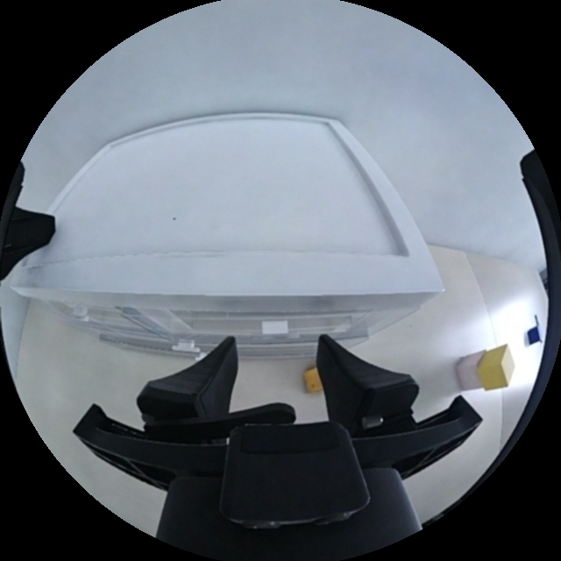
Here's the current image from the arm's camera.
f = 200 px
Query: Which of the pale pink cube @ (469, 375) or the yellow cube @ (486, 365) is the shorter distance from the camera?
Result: Going with the yellow cube.
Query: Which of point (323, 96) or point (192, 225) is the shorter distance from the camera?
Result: Going with point (192, 225).
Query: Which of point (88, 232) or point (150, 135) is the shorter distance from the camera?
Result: Going with point (88, 232).
